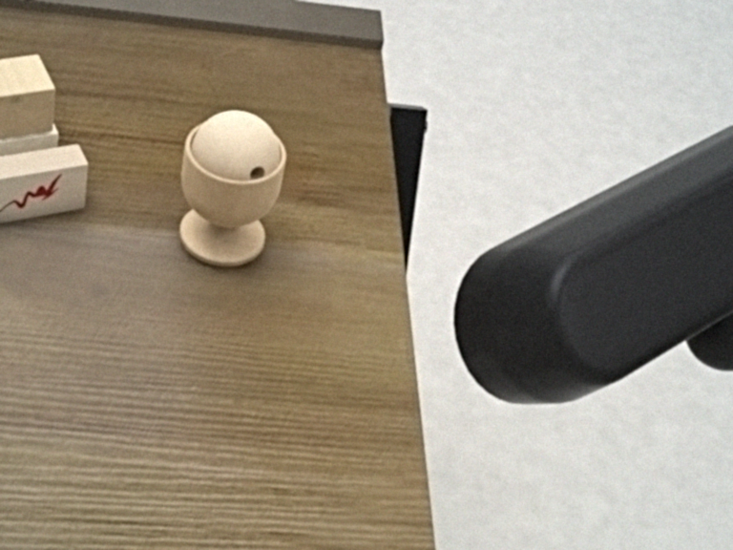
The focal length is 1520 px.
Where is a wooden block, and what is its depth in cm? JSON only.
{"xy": [27, 182], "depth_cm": 72.6}
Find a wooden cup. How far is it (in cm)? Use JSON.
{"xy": [234, 203], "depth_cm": 70.9}
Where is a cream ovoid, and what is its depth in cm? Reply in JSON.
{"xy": [242, 133], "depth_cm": 70.1}
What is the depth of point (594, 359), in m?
0.25
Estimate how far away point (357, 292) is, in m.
0.75
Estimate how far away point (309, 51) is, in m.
0.88
